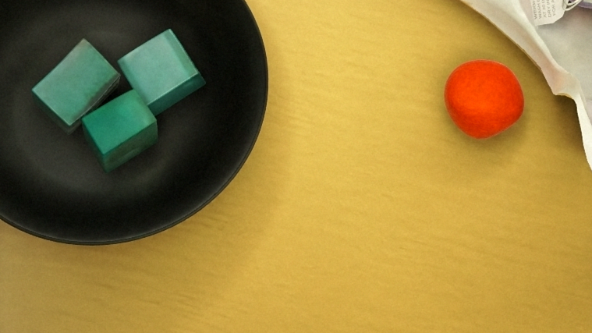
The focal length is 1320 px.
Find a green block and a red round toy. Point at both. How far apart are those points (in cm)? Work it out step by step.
Green block: at (120, 137), depth ≈ 69.4 cm
Red round toy: at (482, 109), depth ≈ 73.6 cm
Gap in the image plane ≈ 19.3 cm
Depth gap = 73.6 − 69.4 = 4.2 cm
Total distance = √(gap in the image plane² + depth gap²) = √(19.3² + 4.2²) = 19.8 cm
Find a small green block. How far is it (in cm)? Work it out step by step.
Position in the image: (164, 83)
Opposite edges: (142, 43), (178, 100)
Size in pixels = √((178 − 142)² + (100 − 43)²) = 67 px
Real size ≈ 3.8 cm
Depth = focal length × real size ÷ size in pixels = 1320 × 3.8 ÷ 67 = 74.9 cm
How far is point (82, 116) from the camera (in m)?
0.70
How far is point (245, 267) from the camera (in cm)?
72.4
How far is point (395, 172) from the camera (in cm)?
75.7
